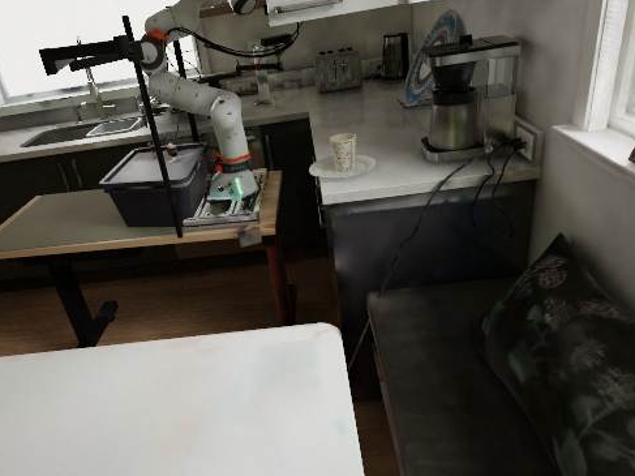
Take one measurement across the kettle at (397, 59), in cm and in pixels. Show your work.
Physical span ≈ 24.7 cm
Edges: (397, 31), (397, 79)
Span in pixels = 79 − 31 = 48 px
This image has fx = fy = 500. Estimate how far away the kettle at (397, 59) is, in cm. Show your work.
Depth = focal length × physical span / span in pixels = 500 × 24.7 / 48 = 257.3 cm
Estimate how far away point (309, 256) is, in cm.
302.8
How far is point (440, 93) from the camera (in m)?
1.583
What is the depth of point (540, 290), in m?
1.217
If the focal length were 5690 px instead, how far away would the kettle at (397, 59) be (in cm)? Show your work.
Depth = focal length × physical span / span in pixels = 5690 × 24.7 / 48 = 2928.0 cm
